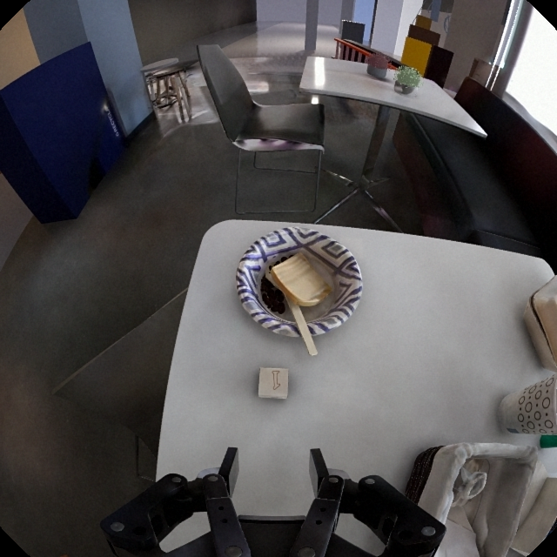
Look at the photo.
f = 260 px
Taking depth into account, what's the distance between the letter cube located at 267,387 and the patterned paper bowl located at 280,245, in cm?
=> Around 18.4 centimetres.
how about the patterned paper bowl located at 280,245, is it farther than 20 centimetres from the camera
Write 1 for yes and 0 for no.
=> 1
camera to the letter cube located at 267,387 distance pls
[cm]
=> 24.4 centimetres, roughly.
Camera-to-surface at 362,430 range, in cm?
=> 24.5 centimetres.
The surface at 229,160 or the surface at 479,357: which one is farther away from the camera?
=> The farther one is the surface at 229,160.
For this image, determine the depth of the beige spoon located at 304,333. [cm]
=> 26.2 centimetres or so.
Estimate how far from the lens the surface at 148,436 is. [cm]
=> Approximately 45.1 centimetres.
What is the depth value of the surface at 395,364, in cm?
=> The depth is 28.3 centimetres.
